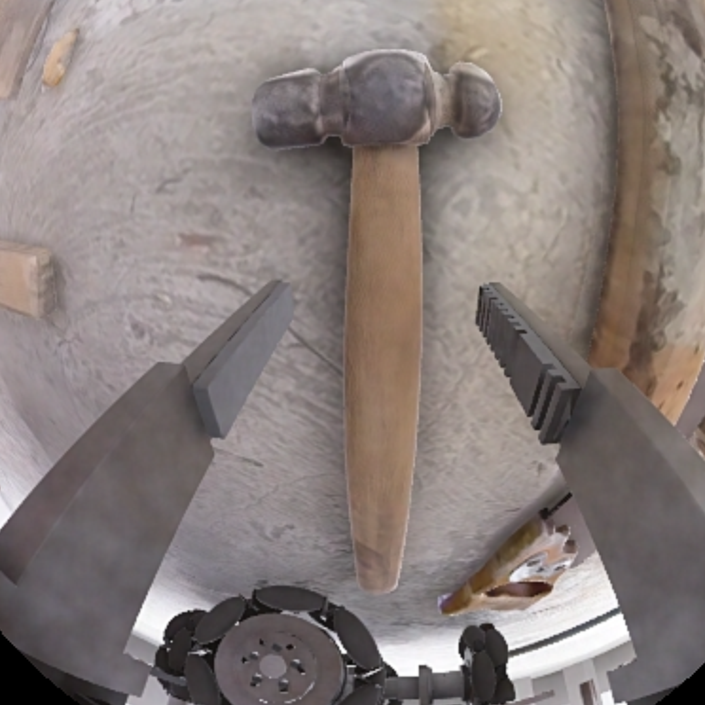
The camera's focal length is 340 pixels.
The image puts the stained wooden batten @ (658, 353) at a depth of 9.1 centimeters.
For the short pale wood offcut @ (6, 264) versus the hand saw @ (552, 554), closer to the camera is the short pale wood offcut.
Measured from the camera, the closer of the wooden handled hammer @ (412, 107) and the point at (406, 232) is the wooden handled hammer @ (412, 107).
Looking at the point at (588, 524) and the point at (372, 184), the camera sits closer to the point at (588, 524).
